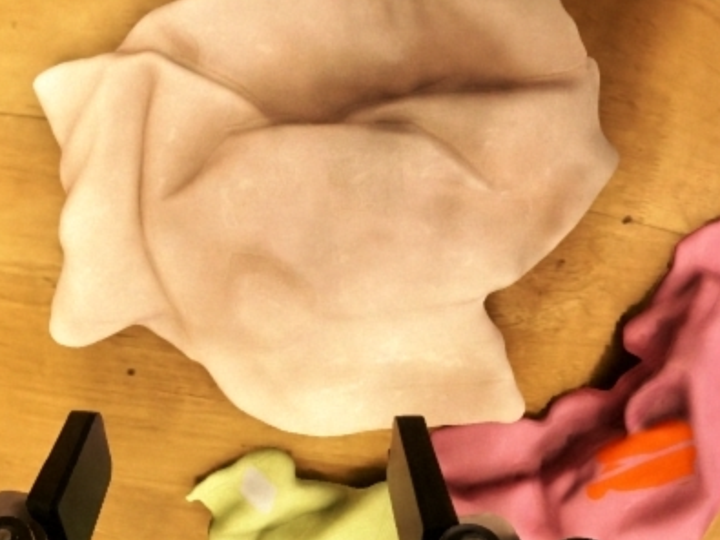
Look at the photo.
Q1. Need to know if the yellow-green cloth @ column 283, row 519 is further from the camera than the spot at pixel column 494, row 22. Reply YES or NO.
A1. YES.

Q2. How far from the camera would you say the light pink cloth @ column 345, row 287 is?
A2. 23.8 cm.

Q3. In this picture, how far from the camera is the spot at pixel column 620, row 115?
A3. 29.3 cm.

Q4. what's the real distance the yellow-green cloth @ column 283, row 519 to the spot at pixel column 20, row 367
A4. 18.3 cm.

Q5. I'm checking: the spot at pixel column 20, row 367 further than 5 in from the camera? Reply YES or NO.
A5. YES.

